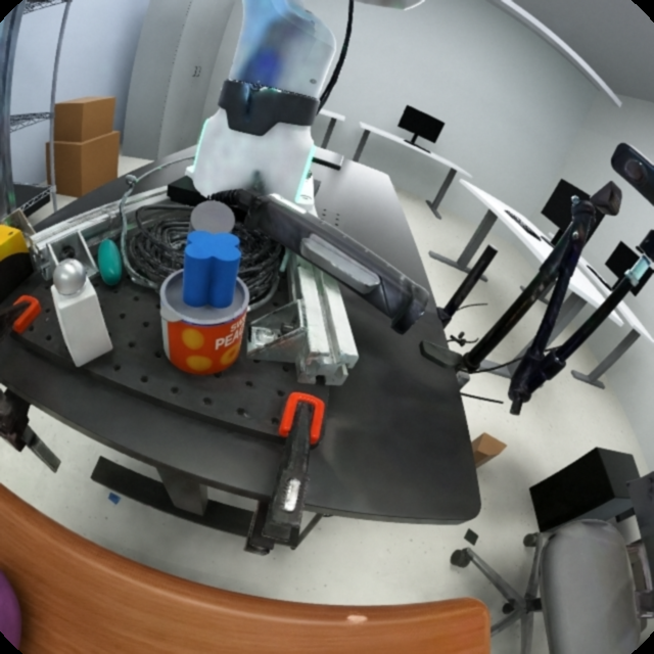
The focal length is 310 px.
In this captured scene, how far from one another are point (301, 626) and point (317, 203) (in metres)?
0.626

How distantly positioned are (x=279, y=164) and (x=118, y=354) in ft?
0.840

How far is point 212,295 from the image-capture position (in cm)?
19.7

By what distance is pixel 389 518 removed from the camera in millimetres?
198

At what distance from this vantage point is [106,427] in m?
0.170

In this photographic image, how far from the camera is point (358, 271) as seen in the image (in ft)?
0.902

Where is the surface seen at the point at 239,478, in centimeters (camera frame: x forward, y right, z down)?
(18.3, -5.8, 10.1)

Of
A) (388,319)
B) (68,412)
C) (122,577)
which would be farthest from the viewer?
(388,319)

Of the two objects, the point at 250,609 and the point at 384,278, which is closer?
the point at 250,609

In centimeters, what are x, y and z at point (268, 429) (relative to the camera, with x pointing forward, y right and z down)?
(20.5, -4.1, 7.2)

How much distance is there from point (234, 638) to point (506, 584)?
3.634 ft

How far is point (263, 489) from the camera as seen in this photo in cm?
18.3

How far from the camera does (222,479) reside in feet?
0.586

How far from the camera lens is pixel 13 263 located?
0.192 meters

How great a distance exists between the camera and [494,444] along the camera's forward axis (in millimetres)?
1017

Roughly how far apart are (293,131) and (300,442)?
31.0cm

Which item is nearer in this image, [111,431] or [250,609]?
[250,609]
